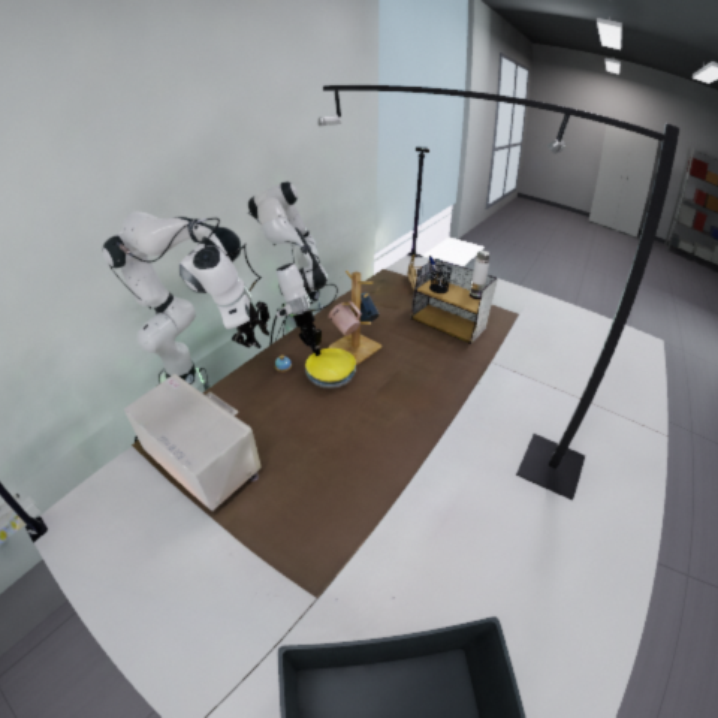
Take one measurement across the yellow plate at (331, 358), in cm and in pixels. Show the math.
Actual span ≈ 17.8 cm
Opposite edges: (305, 364), (354, 364)
Span in the image = 354 - 305 = 49 px
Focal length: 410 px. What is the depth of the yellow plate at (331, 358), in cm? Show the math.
Distance from the camera = focal length · actual span / span in the image = 410 · 17.8 / 49 = 148.9 cm
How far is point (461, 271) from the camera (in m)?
1.71
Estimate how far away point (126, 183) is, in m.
1.37
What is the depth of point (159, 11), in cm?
108.7
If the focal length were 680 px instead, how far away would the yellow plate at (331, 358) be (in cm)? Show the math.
Distance from the camera = focal length · actual span / span in the image = 680 · 17.8 / 49 = 247.0 cm
